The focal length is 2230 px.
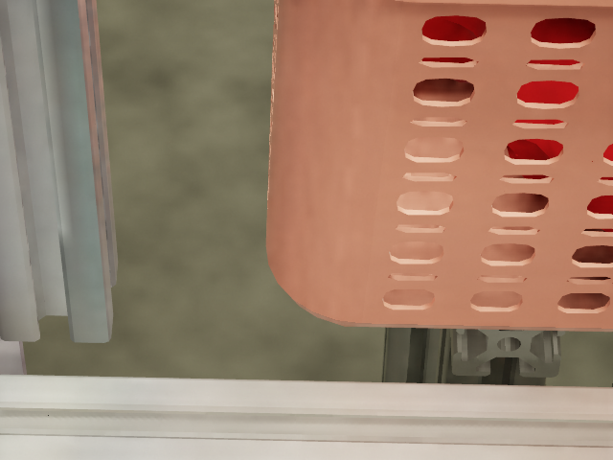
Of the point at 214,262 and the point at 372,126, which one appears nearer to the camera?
the point at 372,126

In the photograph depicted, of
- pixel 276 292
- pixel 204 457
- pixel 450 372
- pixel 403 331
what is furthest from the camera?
pixel 276 292

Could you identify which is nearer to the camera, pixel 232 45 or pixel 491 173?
pixel 491 173

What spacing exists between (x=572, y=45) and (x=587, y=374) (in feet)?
3.50

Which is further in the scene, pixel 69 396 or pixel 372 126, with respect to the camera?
pixel 69 396

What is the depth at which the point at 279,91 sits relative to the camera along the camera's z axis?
1.754ft

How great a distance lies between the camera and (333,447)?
0.57 metres

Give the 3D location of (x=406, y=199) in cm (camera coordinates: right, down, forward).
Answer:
(2.8, -0.8, 62.3)

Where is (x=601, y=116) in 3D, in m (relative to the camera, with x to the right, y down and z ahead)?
(0.068, -0.026, 0.509)

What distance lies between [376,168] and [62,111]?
0.248ft

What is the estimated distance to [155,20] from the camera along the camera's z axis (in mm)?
1755

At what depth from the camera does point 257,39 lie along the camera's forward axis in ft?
5.72

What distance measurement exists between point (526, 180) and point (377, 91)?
0.05m

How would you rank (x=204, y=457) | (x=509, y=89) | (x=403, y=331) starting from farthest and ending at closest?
(x=403, y=331)
(x=204, y=457)
(x=509, y=89)

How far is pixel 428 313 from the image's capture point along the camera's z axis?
0.58 meters

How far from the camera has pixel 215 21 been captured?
5.760 ft

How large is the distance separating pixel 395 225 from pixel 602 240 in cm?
5.2

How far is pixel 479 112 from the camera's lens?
509mm

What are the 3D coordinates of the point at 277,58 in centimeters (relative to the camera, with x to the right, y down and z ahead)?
(-0.7, -4.1, 53.3)

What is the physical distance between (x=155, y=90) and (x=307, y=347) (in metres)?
0.27

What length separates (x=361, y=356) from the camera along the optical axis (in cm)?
154.5

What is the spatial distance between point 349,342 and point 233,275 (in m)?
0.10

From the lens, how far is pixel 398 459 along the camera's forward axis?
1.877ft
